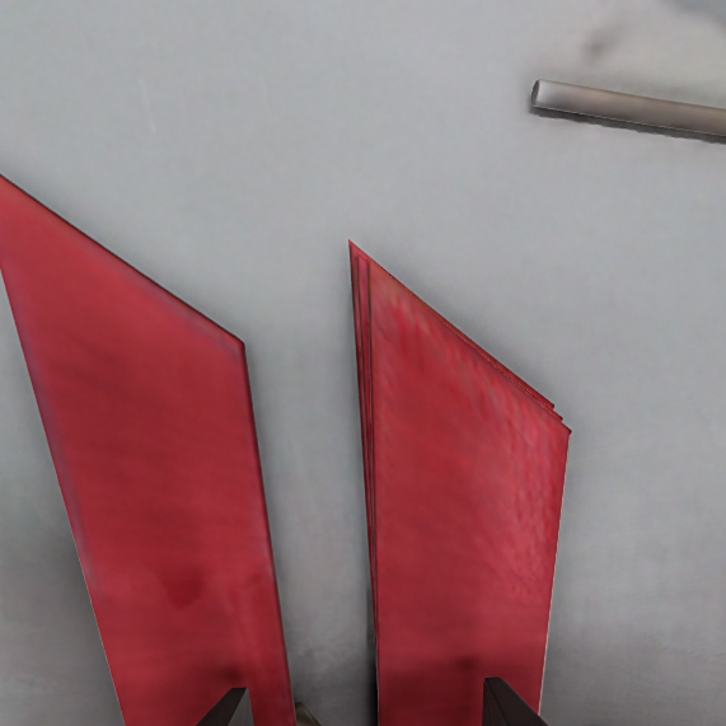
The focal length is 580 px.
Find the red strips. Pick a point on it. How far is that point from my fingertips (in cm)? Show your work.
Where the fingertips would meet: pixel (367, 708), depth ≈ 10.4 cm
Red strips: pixel (450, 459), depth ≈ 9.5 cm
Forward = object depth - fingertip depth = 9.5 - 10.4 = -0.9 cm
Right of the fingertips ≈ 1.4 cm
Down from the fingertips ≈ -4.5 cm
Straight-line distance = √(forward² + right² + down²) = √((-0.9)² + 1.4² + (-4.5)²) = 4.8 cm
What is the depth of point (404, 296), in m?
0.085
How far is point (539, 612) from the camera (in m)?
0.108
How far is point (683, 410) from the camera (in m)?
0.104
